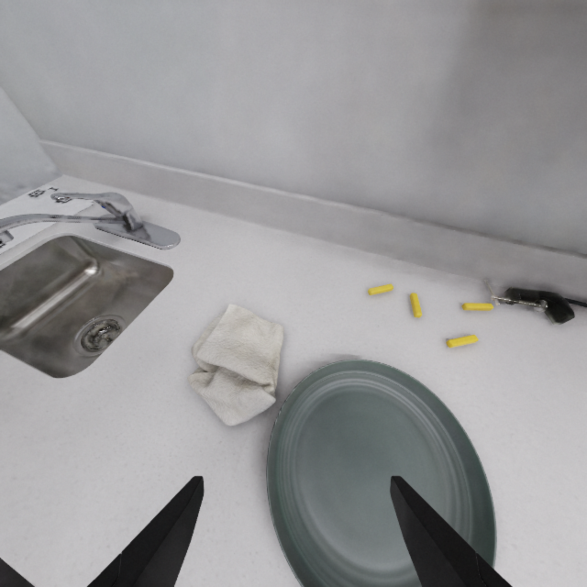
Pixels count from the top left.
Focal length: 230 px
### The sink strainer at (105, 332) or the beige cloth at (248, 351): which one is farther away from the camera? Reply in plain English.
Given the sink strainer at (105, 332) and the beige cloth at (248, 351), the farther one from the lens is the sink strainer.

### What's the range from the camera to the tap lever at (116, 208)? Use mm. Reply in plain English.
Along the camera's viewing axis, the tap lever at (116, 208) is 493 mm out.

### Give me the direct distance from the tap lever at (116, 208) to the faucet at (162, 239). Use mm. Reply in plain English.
The 3D distance between the tap lever at (116, 208) and the faucet at (162, 239) comes to 104 mm.

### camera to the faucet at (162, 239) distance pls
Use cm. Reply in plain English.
The faucet at (162, 239) is at a depth of 53.8 cm.

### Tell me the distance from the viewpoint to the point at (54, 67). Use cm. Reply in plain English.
The point at (54, 67) lies at roughly 49.8 cm from the camera.

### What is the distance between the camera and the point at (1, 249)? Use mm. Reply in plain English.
The point at (1, 249) lies at roughly 527 mm from the camera.

